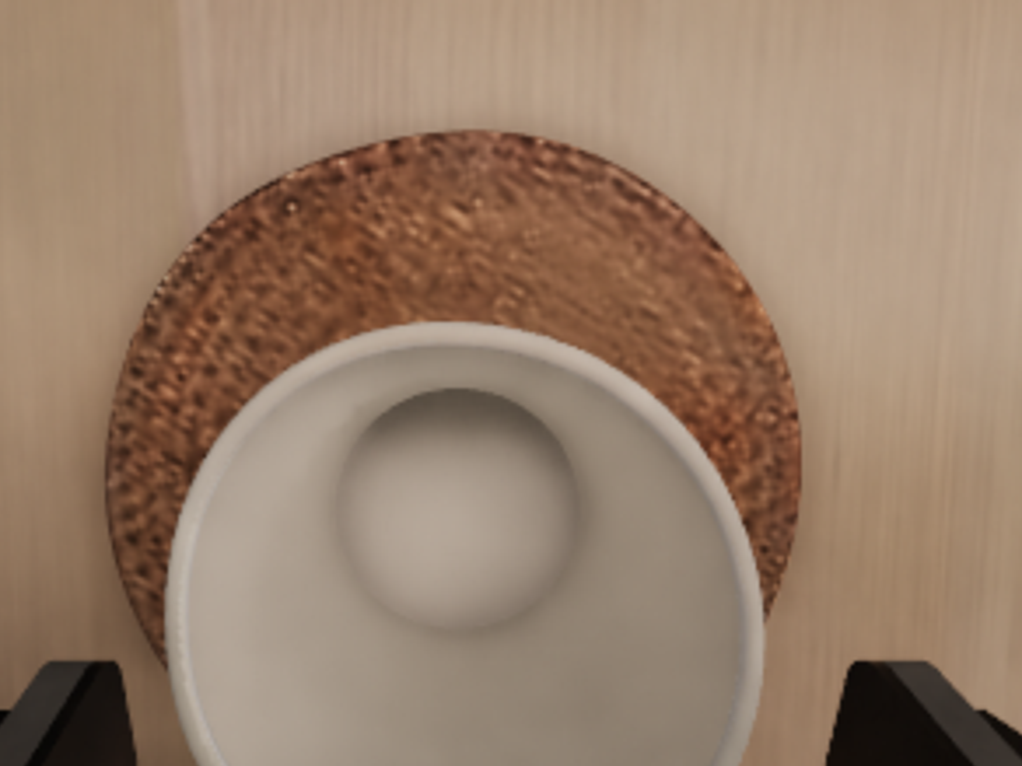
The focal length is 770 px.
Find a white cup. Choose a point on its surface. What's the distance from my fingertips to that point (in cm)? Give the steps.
Where the fingertips would meet: at (480, 687), depth ≈ 9.8 cm
White cup: at (509, 652), depth ≈ 15.3 cm
Forward = object depth − fingertip depth = 15.3 − 9.8 = 5.5 cm
Right of the fingertips ≈ 1.0 cm
Down from the fingertips ≈ 1.2 cm
Straight-line distance = √(forward² + right² + down²) = √(5.5² + 1.0² + 1.2²) = 5.7 cm
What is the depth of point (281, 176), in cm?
16.8
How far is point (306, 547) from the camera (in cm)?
14.4
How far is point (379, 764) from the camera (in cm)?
11.7
